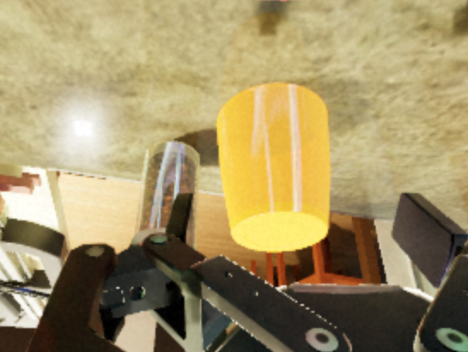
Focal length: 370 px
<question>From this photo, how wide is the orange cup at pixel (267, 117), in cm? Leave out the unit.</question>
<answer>6.4</answer>
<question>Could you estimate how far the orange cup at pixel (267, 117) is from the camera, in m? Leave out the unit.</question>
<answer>0.212</answer>
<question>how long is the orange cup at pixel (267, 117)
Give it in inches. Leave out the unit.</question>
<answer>4.1</answer>
